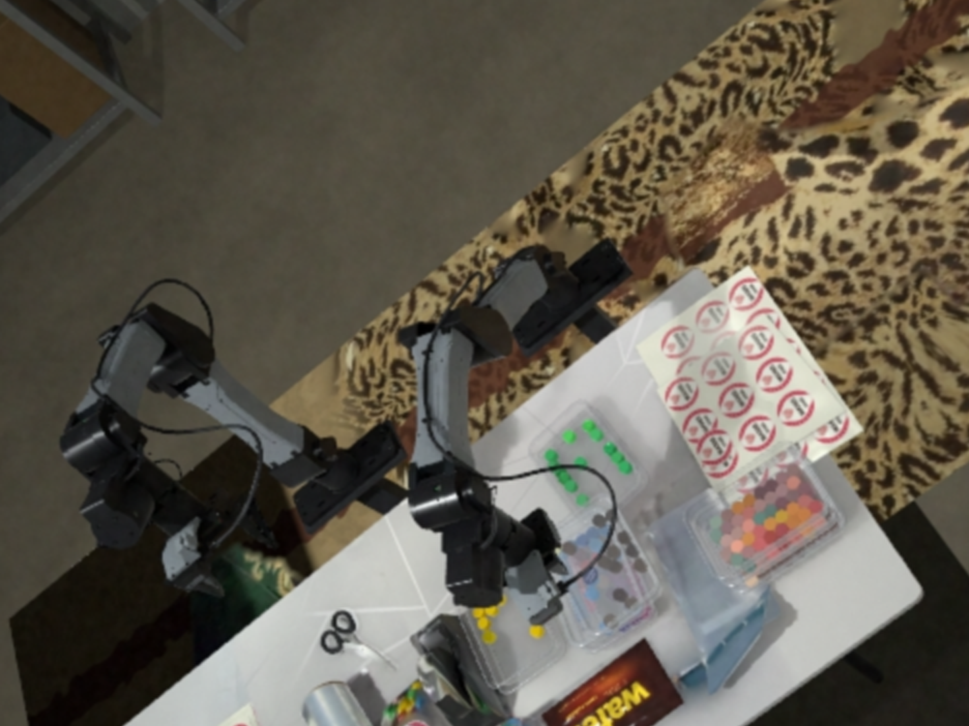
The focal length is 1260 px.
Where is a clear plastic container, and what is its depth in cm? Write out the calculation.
Location: (720, 533)
Edges: (698, 548), (812, 473)
Apparent size = sqrt((812 - 698)^2 + (548 - 473)^2) = 136 px
Physical size: about 17.0 cm
Distance from the camera = focal length * physical size / apparent size = 1260 * 17.0 / 136 = 157.5 cm
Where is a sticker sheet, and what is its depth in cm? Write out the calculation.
Location: (716, 413)
Edges: (684, 438), (805, 362)
Apparent size = sqrt((805 - 684)^2 + (438 - 362)^2) = 143 px
Physical size: about 19.7 cm
Distance from the camera = focal length * physical size / apparent size = 1260 * 19.7 / 143 = 173.6 cm
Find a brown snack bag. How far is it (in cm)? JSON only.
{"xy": [619, 694], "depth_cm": 166.3}
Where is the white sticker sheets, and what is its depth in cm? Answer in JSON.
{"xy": [735, 297], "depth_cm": 182.0}
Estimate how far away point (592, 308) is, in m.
1.969
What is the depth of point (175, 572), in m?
1.531
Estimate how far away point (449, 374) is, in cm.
151.3
